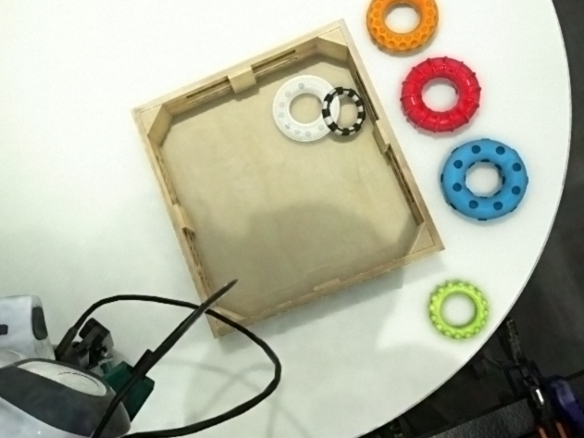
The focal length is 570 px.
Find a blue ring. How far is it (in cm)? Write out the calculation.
Location: (481, 207)
Edge pixels: (446, 160), (521, 198)
Span in pixels = √((521 − 446)² + (198 − 160)²) = 84 px
Real span ≈ 9.6 cm
Depth = focal length × real span ÷ span in pixels = 570 × 9.6 ÷ 84 = 65.1 cm
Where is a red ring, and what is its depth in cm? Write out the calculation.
Location: (451, 120)
Edge pixels: (401, 90), (480, 98)
Span in pixels = √((480 − 401)² + (98 − 90)²) = 79 px
Real span ≈ 9.3 cm
Depth = focal length × real span ÷ span in pixels = 570 × 9.3 ÷ 79 = 67.1 cm
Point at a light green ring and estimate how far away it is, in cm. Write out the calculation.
Location: (441, 295)
Edge pixels: (431, 302), (484, 318)
Span in pixels = √((484 − 431)² + (318 − 302)²) = 55 px
Real span ≈ 6.3 cm
Depth = focal length × real span ÷ span in pixels = 570 × 6.3 ÷ 55 = 65.3 cm
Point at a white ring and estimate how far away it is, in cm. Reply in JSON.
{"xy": [294, 131], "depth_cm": 70.4}
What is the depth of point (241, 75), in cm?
69.4
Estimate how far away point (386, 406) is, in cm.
68.0
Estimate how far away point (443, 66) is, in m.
0.69
